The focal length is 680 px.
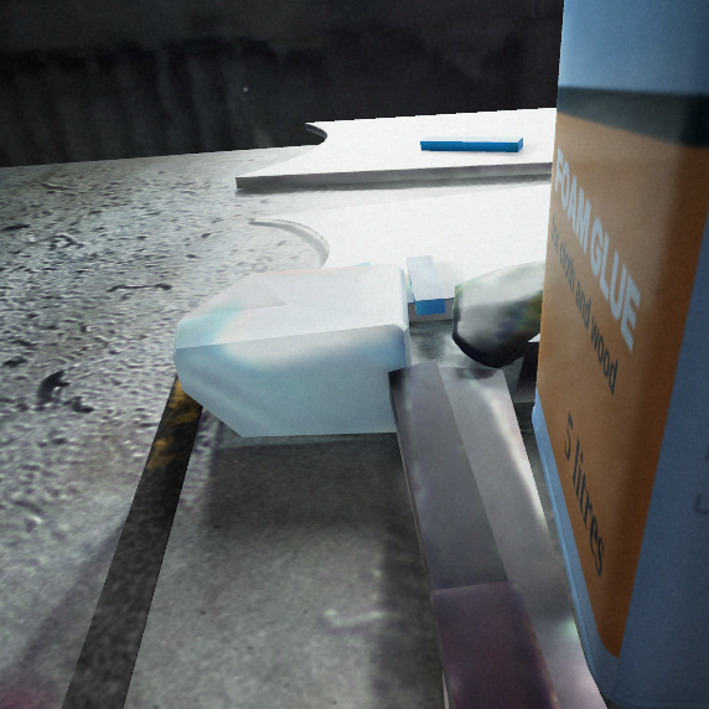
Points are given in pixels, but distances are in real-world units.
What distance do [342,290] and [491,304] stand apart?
84 millimetres

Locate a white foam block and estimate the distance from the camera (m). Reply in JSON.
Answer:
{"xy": [325, 381], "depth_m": 0.346}

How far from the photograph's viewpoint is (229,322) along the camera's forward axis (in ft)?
1.20

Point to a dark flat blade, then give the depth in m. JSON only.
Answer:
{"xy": [82, 705], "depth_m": 0.246}

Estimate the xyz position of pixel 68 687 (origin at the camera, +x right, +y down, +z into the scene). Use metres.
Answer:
(-0.106, 0.124, 0.253)

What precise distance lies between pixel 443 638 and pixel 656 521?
69 mm

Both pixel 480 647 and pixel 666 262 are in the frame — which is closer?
pixel 666 262

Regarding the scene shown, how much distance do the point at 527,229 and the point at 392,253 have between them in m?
0.11

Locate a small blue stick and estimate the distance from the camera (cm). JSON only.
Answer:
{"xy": [471, 145], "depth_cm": 71.3}

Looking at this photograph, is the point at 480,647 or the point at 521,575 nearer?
the point at 480,647

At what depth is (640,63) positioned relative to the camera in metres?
0.17

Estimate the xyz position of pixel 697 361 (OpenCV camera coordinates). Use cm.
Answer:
(7.9, 0.2, 15.9)

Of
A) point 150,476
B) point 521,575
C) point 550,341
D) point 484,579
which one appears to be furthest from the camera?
point 150,476

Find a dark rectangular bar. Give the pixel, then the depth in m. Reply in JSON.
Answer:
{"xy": [518, 698], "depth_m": 0.183}

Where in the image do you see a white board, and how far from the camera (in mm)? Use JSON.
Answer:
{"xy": [357, 156], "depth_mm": 741}

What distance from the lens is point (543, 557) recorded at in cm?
25.0

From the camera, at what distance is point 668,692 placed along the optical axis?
0.731 ft

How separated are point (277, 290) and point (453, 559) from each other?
20.2 cm

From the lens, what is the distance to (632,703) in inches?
8.94

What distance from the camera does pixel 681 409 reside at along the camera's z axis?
0.17 meters

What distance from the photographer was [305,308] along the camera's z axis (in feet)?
1.19

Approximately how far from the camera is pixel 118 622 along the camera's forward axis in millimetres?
275
